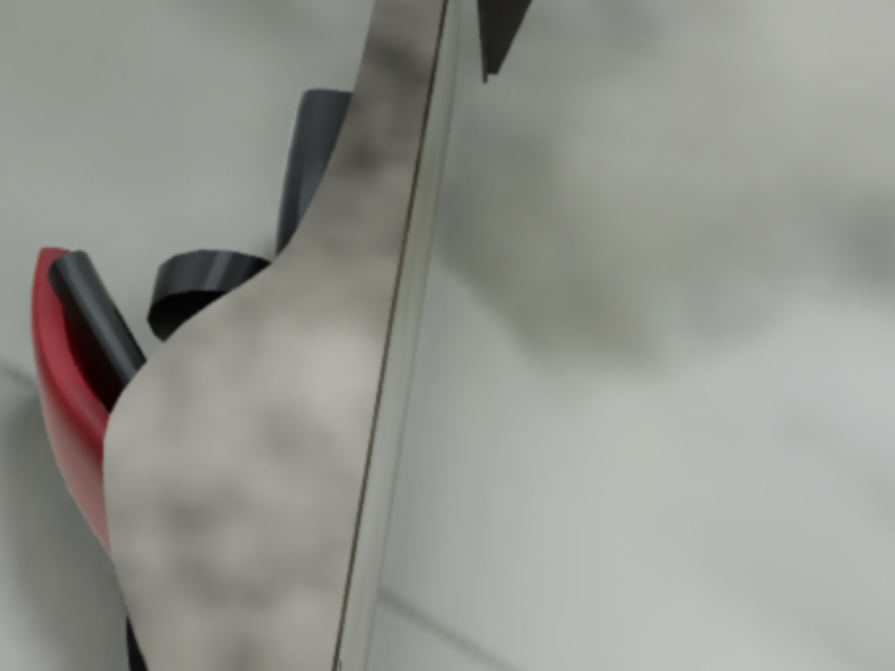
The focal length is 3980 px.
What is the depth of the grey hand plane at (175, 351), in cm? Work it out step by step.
Physical span ≈ 5.8 cm
Endpoints: (31, 330), (411, 387)
Span in pixels = sqrt((411 - 31)^2 + (387 - 330)^2) = 384 px
Depth = focal length * physical span / span in pixels = 3980 * 5.8 / 384 = 60.1 cm
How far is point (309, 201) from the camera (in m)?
0.598
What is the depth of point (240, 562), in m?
0.550
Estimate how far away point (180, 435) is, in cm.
56.1
